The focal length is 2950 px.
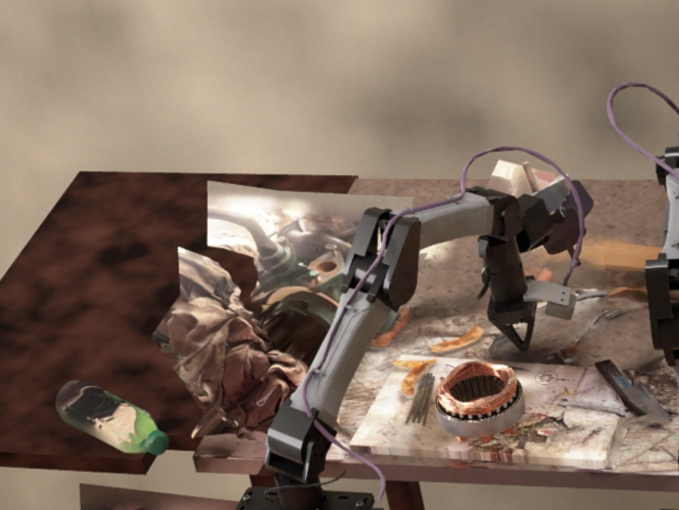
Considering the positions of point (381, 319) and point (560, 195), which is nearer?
point (381, 319)

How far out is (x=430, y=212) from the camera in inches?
169.19

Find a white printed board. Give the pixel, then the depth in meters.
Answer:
(583,442), 4.324 meters

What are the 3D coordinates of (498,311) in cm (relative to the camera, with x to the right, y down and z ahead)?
(24.1, 8.6, 446.7)

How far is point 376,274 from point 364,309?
0.179 feet

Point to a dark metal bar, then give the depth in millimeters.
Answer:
(623, 394), 4374 millimeters

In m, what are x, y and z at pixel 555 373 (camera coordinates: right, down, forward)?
(0.329, 0.181, 4.486)

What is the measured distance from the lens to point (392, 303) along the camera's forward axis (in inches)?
166.73

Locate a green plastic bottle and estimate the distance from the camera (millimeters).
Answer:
(105,412), 4499 millimeters

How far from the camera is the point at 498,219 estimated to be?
4.390 metres

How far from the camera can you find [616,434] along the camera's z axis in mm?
4346

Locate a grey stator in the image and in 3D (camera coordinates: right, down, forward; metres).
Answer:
(500, 407), at (0.237, 0.224, 4.331)

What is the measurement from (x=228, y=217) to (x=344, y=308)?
42.5 cm

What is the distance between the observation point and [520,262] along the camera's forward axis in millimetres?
4463

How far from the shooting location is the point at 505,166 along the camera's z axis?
190.64 inches

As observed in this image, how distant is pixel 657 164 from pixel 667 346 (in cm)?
27.9

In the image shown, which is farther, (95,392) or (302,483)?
(95,392)

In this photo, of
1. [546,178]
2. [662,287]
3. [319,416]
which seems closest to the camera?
[662,287]

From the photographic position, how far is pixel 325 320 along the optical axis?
4504mm

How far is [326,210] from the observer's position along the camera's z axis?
4.655 metres

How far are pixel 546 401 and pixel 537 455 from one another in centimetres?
13.5
